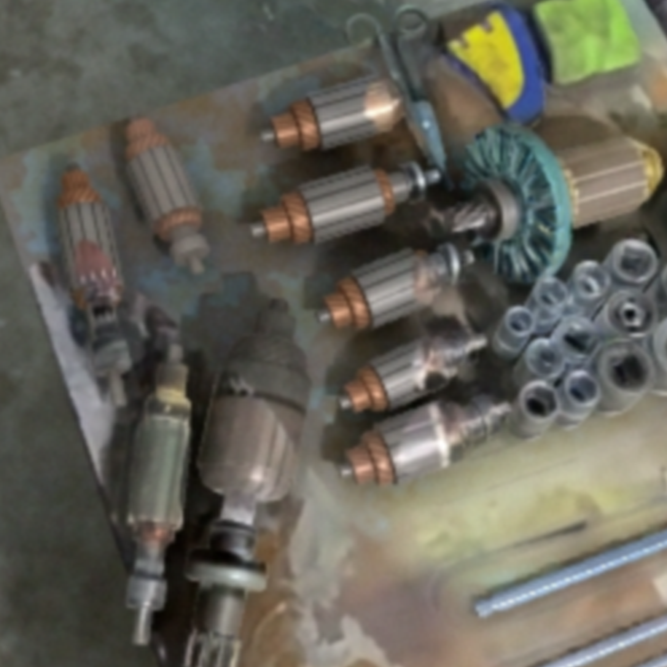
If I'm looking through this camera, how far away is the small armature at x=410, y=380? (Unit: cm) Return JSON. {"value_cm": 58.0}
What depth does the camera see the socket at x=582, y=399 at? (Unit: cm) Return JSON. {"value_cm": 59.0}
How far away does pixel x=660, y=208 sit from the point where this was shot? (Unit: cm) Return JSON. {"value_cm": 64.8}
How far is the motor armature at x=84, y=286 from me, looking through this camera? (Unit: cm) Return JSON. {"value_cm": 58.5}
